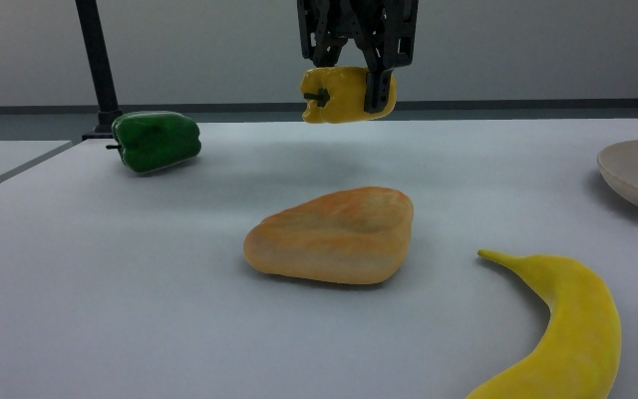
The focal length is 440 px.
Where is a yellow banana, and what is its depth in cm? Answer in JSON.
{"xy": [565, 361], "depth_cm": 18.3}
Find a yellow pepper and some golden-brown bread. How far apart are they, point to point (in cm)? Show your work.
Yellow pepper: pixel (344, 84), depth ≈ 38.9 cm
Golden-brown bread: pixel (352, 228), depth ≈ 29.6 cm
Offset in the image plane ≈ 12.2 cm
Depth offset = 38.9 − 29.6 = 9.3 cm
Total distance = √(offset in the image plane² + depth offset²) = √(12.2² + 9.3²) = 15.3 cm
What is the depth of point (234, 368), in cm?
22.6
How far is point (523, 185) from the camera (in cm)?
44.0
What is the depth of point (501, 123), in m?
0.664
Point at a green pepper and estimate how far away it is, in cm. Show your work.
Pixel: (172, 131)
Edge pixels: (117, 143), (199, 140)
Span in the image = √((199 − 117)² + (143 − 140)²) = 82 px
True span ≈ 9.0 cm
Depth = focal length × true span / span in the image = 440 × 9.0 / 82 = 48.3 cm
